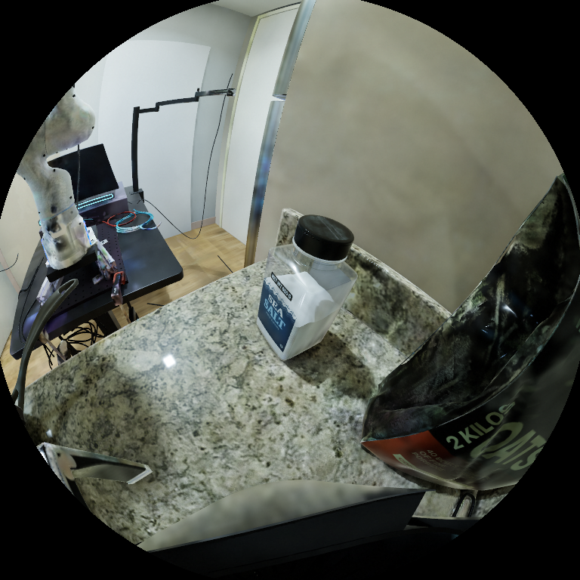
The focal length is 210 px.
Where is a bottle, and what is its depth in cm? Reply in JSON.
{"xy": [300, 276], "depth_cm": 18.0}
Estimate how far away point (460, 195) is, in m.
0.175
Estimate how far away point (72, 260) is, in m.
0.303
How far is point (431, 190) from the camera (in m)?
0.199
